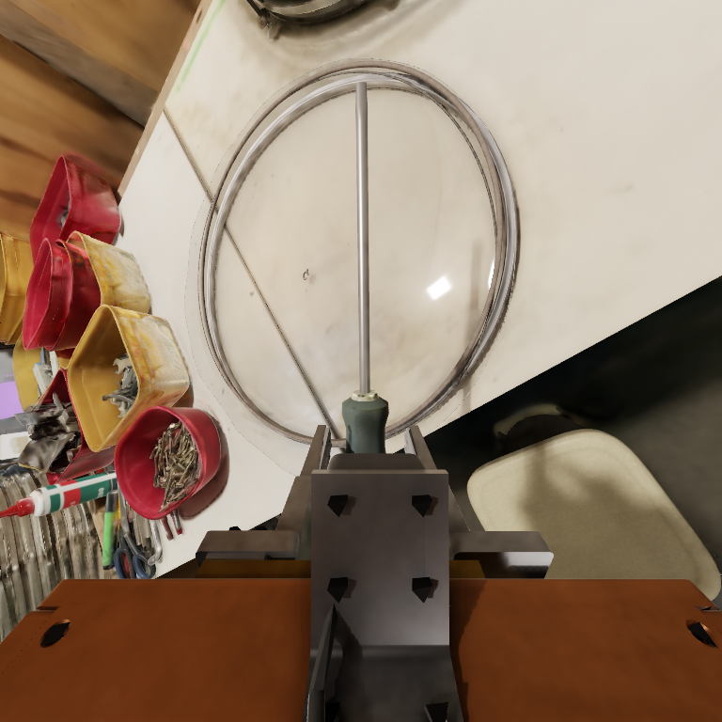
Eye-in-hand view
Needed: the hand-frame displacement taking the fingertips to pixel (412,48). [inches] 1.8 inches to the right, 10.5 inches up and 9.2 inches forward
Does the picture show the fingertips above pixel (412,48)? no
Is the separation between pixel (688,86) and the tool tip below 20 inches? yes
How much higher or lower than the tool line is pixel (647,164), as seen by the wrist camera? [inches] 5.7 inches up
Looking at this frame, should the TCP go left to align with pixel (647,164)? no
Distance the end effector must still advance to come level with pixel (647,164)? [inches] 4.1 inches
